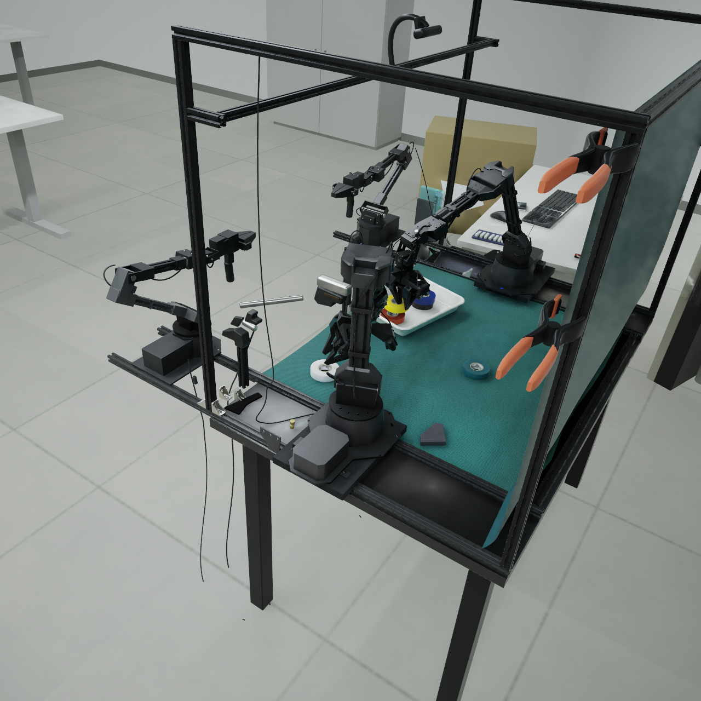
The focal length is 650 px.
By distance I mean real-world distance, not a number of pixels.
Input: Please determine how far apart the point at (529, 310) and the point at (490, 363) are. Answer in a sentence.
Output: The distance from the point at (529, 310) to the point at (490, 363) is 35 cm.
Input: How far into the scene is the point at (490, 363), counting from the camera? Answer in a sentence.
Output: The point at (490, 363) lies at roughly 180 cm from the camera.
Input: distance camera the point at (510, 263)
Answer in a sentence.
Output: The z-distance from the camera to the point at (510, 263) is 208 cm.
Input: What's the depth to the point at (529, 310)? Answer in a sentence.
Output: The point at (529, 310) lies at roughly 206 cm from the camera.
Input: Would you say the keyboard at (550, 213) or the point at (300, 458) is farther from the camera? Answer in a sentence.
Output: In this photo, of the keyboard at (550, 213) and the point at (300, 458), the more distant one is the keyboard at (550, 213).
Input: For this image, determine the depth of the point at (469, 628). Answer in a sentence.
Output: The point at (469, 628) appears at a camera distance of 143 cm.
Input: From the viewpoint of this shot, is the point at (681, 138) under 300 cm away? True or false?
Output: True.
